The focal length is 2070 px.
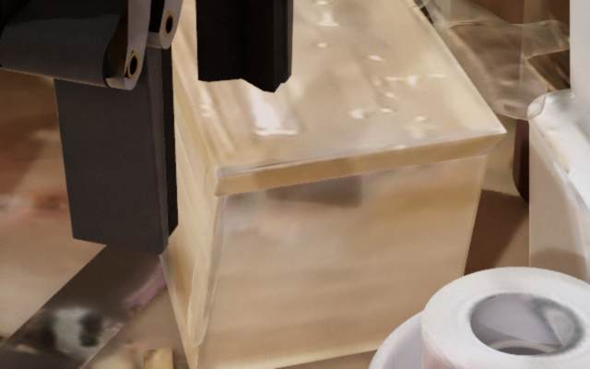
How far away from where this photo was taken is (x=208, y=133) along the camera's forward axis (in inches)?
25.63

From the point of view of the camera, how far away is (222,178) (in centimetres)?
63.0

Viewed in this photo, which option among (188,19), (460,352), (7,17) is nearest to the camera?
(7,17)

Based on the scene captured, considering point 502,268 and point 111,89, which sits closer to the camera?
point 111,89

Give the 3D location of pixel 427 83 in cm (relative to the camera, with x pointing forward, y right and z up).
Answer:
(67.6, 4.3, 3.3)

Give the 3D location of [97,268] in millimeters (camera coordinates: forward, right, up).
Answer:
(749, -71, -30)

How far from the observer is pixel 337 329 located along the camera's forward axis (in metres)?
0.694

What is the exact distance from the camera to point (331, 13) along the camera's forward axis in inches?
28.17

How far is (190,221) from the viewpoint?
2.269ft

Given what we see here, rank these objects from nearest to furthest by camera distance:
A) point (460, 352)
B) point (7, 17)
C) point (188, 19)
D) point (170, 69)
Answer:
point (7, 17)
point (170, 69)
point (460, 352)
point (188, 19)

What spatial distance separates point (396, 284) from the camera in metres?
0.688

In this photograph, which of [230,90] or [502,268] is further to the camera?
[230,90]

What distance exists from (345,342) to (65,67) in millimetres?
287

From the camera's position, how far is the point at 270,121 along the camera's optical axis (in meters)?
0.657

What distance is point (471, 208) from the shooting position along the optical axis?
0.675 metres

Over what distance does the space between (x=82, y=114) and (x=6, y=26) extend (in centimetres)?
3.7

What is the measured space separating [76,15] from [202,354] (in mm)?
262

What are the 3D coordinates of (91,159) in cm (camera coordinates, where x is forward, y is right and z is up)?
(47.2, -4.6, 0.6)

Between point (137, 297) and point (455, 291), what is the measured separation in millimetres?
172

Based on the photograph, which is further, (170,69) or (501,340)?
(501,340)

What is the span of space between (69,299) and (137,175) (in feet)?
0.887

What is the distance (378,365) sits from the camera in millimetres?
591

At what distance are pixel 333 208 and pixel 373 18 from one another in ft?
0.277
